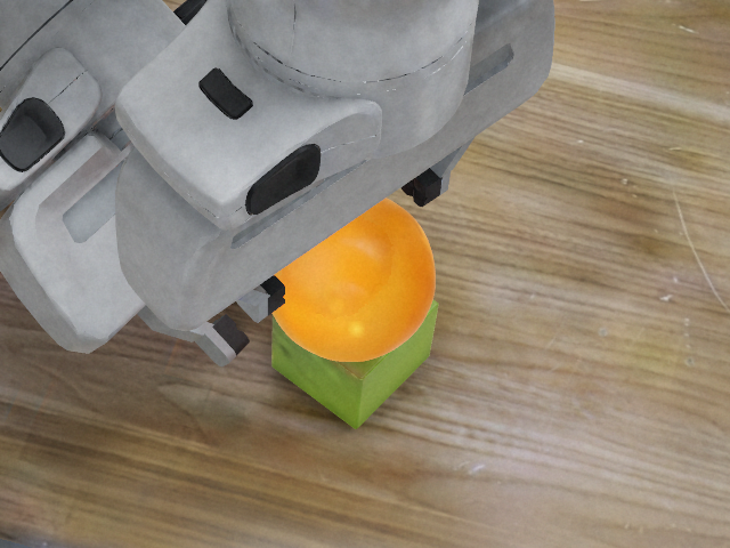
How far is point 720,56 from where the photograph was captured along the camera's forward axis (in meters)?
0.967

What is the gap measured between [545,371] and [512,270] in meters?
0.061

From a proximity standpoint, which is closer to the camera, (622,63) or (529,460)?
(529,460)

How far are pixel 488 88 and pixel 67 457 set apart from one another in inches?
11.14

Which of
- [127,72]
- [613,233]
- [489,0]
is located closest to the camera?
[489,0]

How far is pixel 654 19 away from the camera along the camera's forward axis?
0.979m

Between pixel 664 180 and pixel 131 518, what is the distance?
33.5 centimetres

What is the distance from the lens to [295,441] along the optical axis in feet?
2.732

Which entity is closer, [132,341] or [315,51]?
[315,51]

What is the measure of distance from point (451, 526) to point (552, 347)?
111mm

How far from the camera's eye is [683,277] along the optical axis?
88.9 cm

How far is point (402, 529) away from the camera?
811mm

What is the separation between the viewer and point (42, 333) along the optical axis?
859 mm

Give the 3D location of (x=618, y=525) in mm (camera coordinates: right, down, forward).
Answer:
(120, 119, 815)

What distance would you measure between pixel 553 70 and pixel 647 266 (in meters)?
0.134

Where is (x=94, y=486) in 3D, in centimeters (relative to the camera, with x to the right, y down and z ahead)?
(-12.8, 10.1, 81.7)

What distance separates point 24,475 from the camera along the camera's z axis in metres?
0.819

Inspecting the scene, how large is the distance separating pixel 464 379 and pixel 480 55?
0.230 m

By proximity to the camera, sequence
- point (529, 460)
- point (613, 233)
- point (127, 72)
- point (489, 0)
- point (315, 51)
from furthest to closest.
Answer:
point (613, 233), point (529, 460), point (127, 72), point (489, 0), point (315, 51)

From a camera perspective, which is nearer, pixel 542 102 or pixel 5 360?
pixel 5 360

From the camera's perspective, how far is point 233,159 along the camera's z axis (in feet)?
1.927

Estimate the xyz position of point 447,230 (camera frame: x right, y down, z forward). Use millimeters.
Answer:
(43, -23, 900)

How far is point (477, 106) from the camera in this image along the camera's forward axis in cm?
69.9
